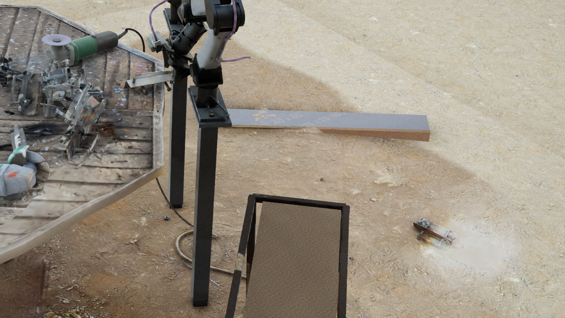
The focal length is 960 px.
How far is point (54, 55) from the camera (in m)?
2.999
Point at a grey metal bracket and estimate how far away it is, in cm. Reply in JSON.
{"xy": [73, 116], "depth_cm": 258.7}
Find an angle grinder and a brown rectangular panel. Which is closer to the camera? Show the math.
Angle grinder: pixel (14, 176), depth ~ 237.3 cm
Brown rectangular panel: pixel (288, 284), depth ~ 268.1 cm
Compare the depths: 237.3 < 268.1
Closer to the camera: angle grinder
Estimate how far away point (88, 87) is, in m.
2.672
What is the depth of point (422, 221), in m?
3.758
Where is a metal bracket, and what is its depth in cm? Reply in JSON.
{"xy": [157, 78], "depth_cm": 297.3}
